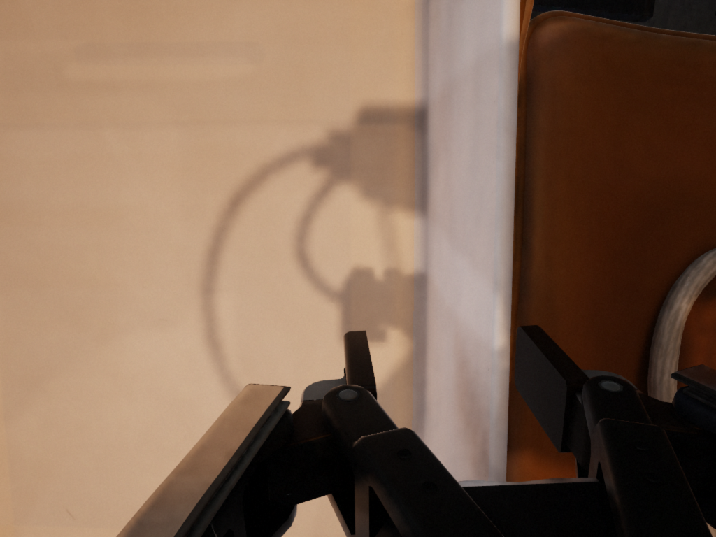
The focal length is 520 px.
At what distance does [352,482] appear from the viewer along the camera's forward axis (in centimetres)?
12.1

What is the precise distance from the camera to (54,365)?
301 millimetres

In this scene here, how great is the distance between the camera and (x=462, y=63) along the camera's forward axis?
0.159 meters

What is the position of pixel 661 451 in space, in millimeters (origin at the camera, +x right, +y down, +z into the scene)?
(54, 32, 92)

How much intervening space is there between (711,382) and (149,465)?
29.0 cm

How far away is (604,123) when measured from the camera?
0.917 feet

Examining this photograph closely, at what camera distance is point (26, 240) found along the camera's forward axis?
29.3 centimetres

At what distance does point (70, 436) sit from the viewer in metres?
0.306

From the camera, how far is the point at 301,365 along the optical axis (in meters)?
0.291

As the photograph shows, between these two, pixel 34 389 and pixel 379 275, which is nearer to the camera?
pixel 379 275

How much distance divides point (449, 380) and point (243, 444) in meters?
0.113

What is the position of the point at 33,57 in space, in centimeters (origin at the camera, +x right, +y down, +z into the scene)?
(-17.5, -11.3, 27.9)

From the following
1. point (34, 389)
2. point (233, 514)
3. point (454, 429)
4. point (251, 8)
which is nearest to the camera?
point (233, 514)

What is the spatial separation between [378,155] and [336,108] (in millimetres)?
33

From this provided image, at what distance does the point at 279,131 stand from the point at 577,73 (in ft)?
0.525

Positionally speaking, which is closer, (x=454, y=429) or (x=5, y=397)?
(x=454, y=429)

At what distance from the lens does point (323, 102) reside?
273mm
